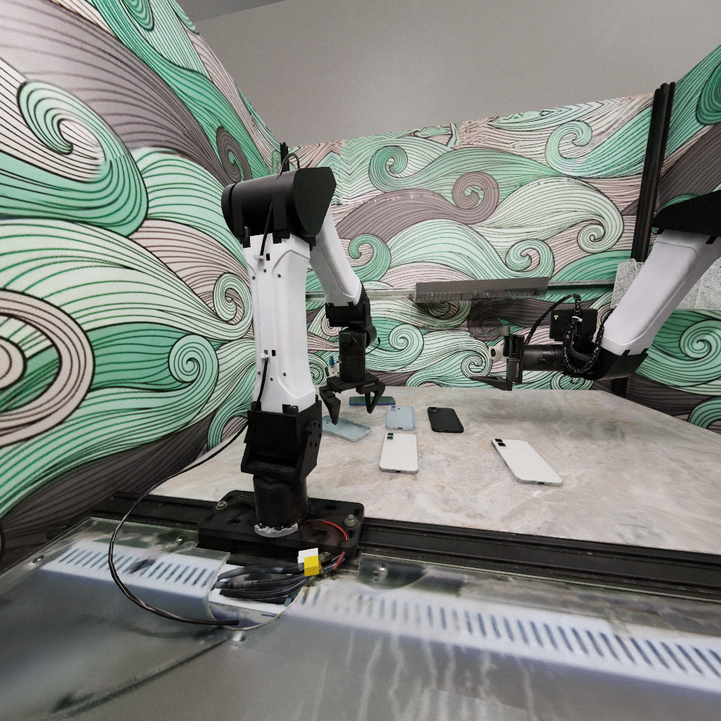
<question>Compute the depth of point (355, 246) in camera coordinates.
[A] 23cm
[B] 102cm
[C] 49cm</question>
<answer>B</answer>
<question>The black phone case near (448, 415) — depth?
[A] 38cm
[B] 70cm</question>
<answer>B</answer>
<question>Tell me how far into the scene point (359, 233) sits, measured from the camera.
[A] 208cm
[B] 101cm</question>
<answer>B</answer>
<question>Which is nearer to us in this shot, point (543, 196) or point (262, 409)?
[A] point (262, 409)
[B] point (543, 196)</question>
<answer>A</answer>
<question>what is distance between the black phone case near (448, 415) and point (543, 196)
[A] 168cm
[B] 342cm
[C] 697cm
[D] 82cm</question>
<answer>D</answer>
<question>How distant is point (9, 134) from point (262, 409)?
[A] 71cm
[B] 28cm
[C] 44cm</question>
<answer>C</answer>
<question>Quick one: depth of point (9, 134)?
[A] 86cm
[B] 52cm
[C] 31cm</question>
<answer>C</answer>
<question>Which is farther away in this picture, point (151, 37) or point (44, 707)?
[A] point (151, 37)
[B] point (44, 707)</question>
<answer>A</answer>
